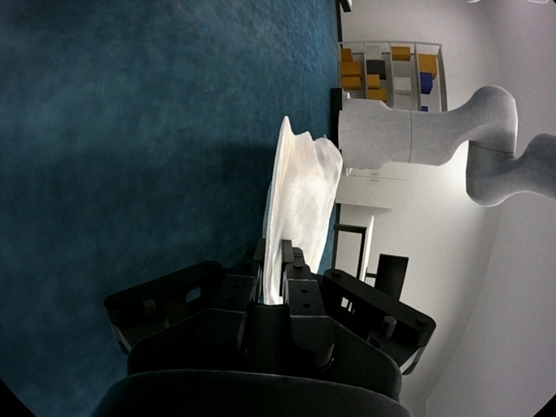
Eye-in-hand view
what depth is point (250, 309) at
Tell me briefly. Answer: Point (250, 309) is at a depth of 8.3 cm.
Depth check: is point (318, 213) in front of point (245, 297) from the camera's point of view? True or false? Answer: False.
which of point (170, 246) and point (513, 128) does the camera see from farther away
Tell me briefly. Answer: Looking at point (170, 246) and point (513, 128), the one further back is point (513, 128).
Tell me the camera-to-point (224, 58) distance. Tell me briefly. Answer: The camera sees point (224, 58) at a depth of 15.8 cm.
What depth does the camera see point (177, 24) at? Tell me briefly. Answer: Looking through the camera, point (177, 24) is about 11.1 cm away.
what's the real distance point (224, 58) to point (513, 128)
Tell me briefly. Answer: The estimated distance from point (513, 128) to point (224, 58) is 50.4 cm.
